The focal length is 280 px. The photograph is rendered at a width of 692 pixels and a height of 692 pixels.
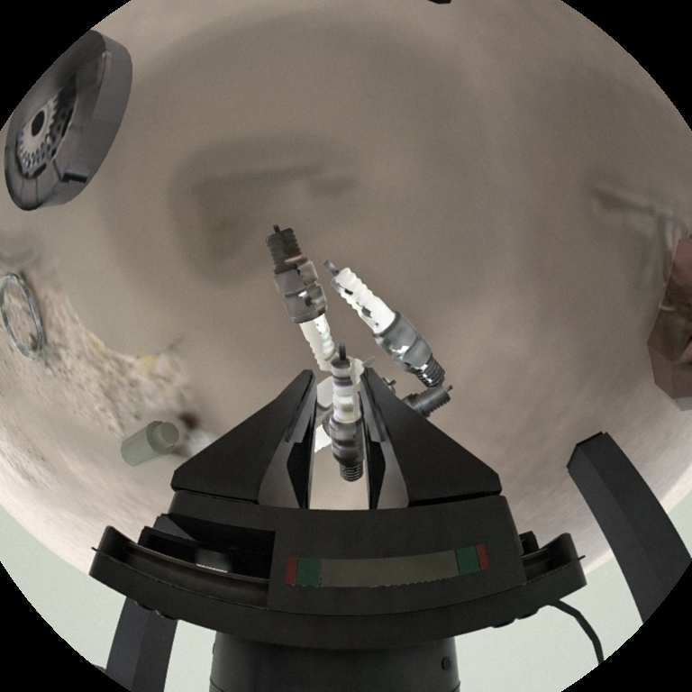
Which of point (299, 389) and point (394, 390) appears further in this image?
point (394, 390)

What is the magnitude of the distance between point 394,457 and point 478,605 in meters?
0.038

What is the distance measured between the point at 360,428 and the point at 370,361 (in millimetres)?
32

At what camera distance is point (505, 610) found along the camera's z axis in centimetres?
2.6

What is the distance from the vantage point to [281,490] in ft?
0.210

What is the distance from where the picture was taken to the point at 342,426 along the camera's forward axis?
0.124 metres

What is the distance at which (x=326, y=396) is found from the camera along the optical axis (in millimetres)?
140

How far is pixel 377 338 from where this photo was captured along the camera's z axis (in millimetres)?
126

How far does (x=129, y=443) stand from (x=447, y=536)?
218mm

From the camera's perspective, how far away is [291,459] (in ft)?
0.334

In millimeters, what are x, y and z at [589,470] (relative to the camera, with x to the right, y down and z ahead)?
(224, 115, 171)

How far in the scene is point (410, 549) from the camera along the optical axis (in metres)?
0.037

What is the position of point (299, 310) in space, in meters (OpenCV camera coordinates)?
(-0.019, -0.015, 0.115)

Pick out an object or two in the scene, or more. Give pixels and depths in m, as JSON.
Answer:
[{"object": "spark plug", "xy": [351, 452], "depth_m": 0.129}, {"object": "thin grey ring", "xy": [31, 303], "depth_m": 0.118}, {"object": "small socket", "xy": [156, 436], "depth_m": 0.152}]

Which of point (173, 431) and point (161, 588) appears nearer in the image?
point (161, 588)

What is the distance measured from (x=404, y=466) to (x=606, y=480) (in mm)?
251

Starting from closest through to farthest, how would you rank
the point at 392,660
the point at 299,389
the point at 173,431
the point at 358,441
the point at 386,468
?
the point at 392,660 < the point at 386,468 < the point at 299,389 < the point at 358,441 < the point at 173,431

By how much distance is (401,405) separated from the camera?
8.2 cm
